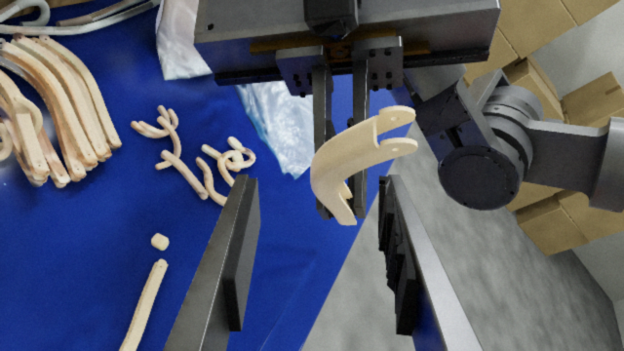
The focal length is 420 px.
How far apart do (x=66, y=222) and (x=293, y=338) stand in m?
0.254

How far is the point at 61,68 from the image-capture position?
372 millimetres

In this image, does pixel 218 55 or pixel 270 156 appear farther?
pixel 270 156

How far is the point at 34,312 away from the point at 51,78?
0.194m

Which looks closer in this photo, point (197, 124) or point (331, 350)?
point (197, 124)

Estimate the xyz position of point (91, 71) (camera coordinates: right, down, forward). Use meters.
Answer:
(-0.225, -0.106, 0.425)

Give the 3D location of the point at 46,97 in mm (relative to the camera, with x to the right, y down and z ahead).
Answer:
(-236, -69, 370)

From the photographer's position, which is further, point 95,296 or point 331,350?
point 331,350

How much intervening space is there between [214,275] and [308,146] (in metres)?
0.511

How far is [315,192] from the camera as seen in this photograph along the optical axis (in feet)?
0.500

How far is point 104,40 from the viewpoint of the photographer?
45.3 centimetres

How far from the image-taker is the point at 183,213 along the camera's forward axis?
0.425 m

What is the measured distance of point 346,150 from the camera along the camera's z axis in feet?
0.373

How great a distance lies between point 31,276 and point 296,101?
16.46 inches

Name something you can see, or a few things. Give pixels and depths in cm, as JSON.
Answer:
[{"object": "light grey cable", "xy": [6, 15], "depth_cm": 36.2}, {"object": "beige hook", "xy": [162, 123], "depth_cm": 44.1}, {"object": "beige curved bar", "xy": [344, 158], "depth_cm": 11.5}]

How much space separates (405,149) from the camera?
0.347ft

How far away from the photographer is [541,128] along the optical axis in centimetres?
40.7

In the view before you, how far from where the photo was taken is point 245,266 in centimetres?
11.3
